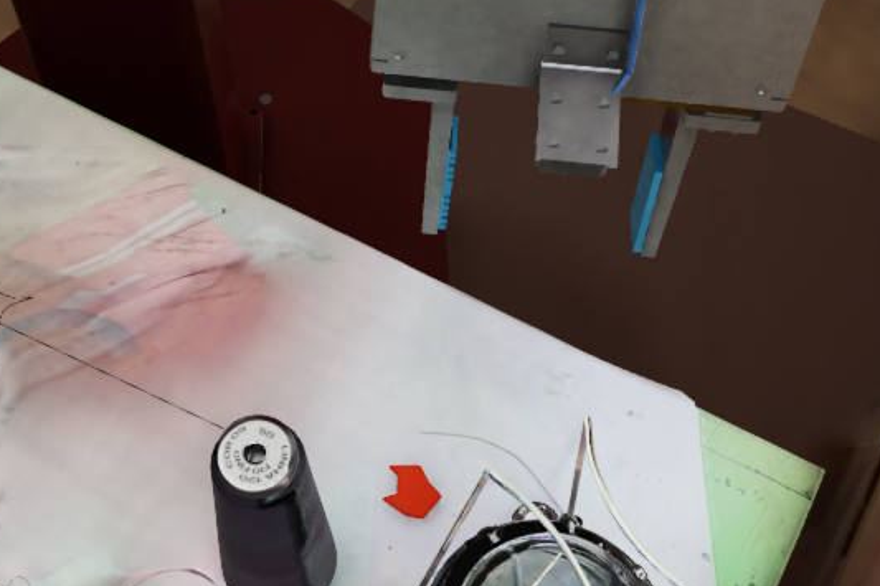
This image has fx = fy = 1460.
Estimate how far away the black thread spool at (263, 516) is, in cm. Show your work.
Real span ≈ 4.3 cm
Endpoints: (218, 532), (320, 498)
Apparent span = √((320 - 218)² + (532 - 498)²) = 108 px
Distance from the camera = focal length · real span / apparent span = 1460 · 4.3 / 108 = 58.1 cm
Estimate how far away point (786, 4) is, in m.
0.472
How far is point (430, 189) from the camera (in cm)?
56.8
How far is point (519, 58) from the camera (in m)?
0.502
